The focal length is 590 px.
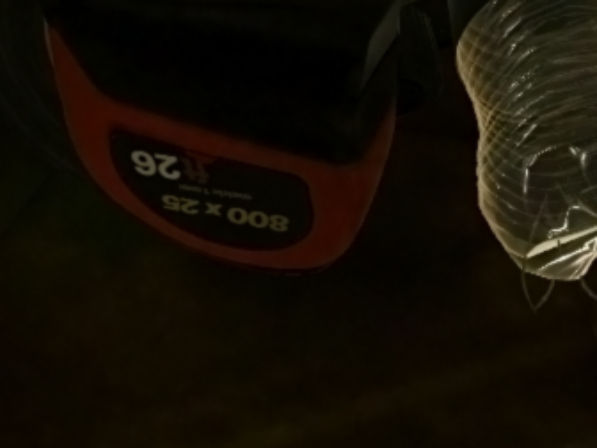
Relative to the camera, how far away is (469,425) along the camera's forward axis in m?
0.178

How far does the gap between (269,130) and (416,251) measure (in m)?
0.126

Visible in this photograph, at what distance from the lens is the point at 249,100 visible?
0.124 meters

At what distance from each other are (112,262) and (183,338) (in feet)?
0.158

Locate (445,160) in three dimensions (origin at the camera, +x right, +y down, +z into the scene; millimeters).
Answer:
(74, -32, 287)

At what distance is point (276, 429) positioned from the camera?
184 millimetres

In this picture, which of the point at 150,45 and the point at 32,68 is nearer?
the point at 150,45

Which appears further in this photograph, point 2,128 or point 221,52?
point 2,128

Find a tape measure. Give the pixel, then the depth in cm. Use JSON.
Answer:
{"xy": [221, 136], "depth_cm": 13.3}

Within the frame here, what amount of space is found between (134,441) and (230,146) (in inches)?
3.98

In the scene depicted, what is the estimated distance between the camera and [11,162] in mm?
250

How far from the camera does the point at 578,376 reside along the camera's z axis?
0.186 m

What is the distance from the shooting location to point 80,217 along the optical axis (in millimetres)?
257

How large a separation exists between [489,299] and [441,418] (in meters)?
0.054

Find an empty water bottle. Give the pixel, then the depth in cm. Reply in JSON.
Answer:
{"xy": [549, 66], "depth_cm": 12.5}

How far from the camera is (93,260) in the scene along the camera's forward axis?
0.786ft

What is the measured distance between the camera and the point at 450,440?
175mm

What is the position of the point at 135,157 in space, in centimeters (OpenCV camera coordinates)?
(-3.8, -1.7, 14.8)

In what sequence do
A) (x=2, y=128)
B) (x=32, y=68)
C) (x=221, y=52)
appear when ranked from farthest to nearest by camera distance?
(x=2, y=128) > (x=32, y=68) > (x=221, y=52)
